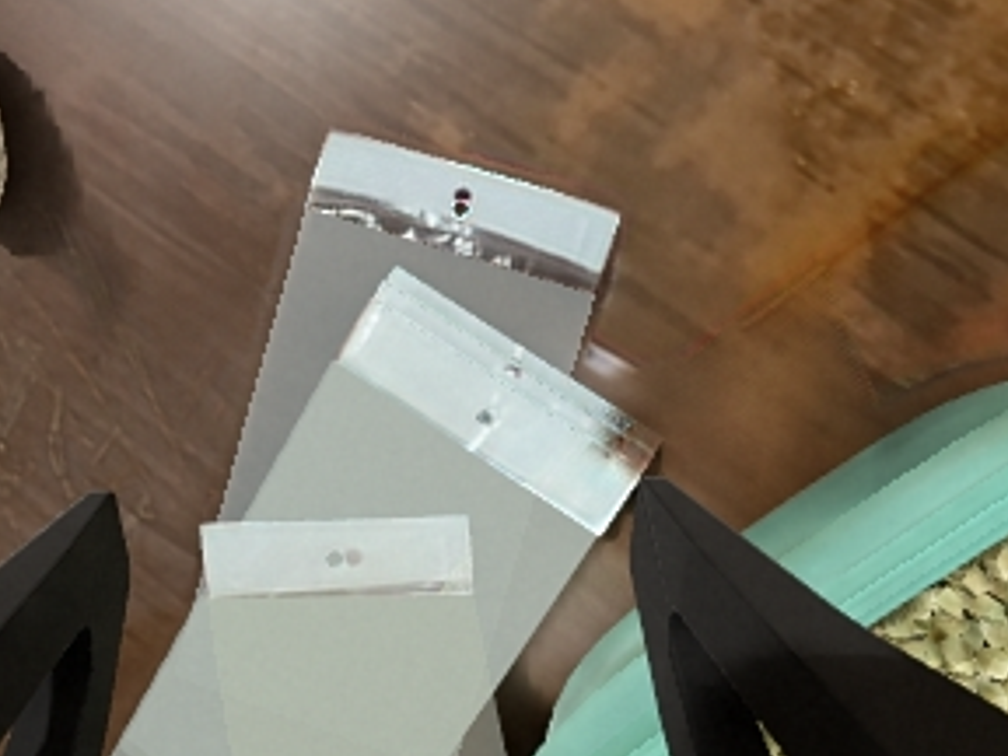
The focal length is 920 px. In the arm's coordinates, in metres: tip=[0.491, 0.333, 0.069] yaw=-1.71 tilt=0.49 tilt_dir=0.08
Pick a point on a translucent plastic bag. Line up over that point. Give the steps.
Translucent plastic bag: at (320, 726)
Going straight down, the gripper lands at: (440, 353)
Offset right in the image ≈ -0.039 m
Offset up in the image ≈ -0.111 m
Image right, in the arm's axes = (cos(yaw), sin(yaw)) = (cos(-1.71), sin(-1.71)) = (-0.139, -0.990)
Image up, in the arm's axes = (-sin(yaw), cos(yaw)) = (0.990, -0.139)
Move = offset right * image right + offset up * image up = -0.039 * (-0.139, -0.990) + (-0.111) * (0.990, -0.139) = (-0.104, 0.054) m
New position = tip + move = (0.491, 0.333) + (-0.104, 0.054) = (0.387, 0.387) m
Length of the move = sqrt((-0.104)^2 + 0.054^2) = 0.117 m
Already lined up (within 0.02 m)? 0.117 >= 0.02, so no
